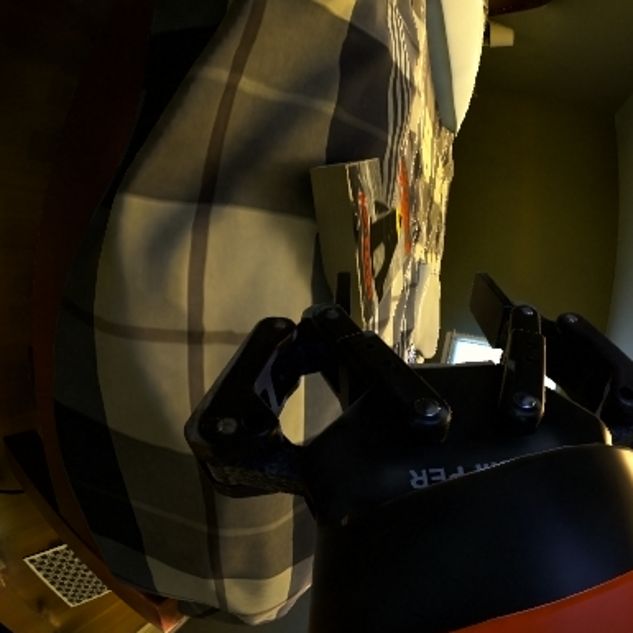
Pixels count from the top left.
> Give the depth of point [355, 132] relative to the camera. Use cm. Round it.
21 centimeters
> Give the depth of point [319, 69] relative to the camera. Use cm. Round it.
18 centimeters
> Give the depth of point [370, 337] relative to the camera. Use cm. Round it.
10 centimeters
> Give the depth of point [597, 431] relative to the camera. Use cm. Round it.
6 centimeters
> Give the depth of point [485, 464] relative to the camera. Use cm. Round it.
6 centimeters
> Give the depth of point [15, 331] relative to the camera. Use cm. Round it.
48 centimeters
